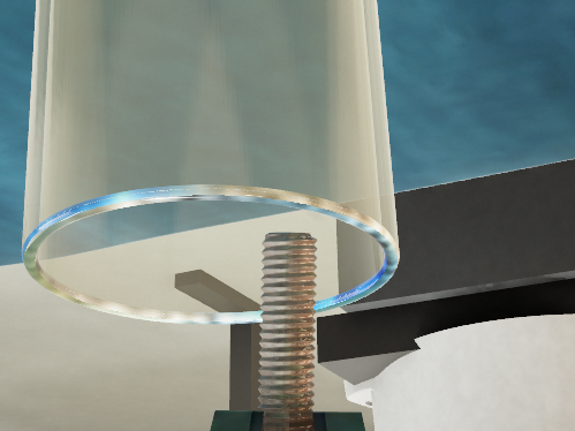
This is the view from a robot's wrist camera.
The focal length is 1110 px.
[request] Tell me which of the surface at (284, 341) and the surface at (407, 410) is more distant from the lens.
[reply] The surface at (407, 410)
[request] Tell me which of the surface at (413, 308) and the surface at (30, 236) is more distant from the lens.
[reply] The surface at (413, 308)
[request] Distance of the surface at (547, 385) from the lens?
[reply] 45.5 cm
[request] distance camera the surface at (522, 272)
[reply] 46.7 cm
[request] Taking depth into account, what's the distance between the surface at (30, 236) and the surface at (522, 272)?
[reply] 34.3 cm
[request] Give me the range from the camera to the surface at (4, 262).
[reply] 43.3 cm
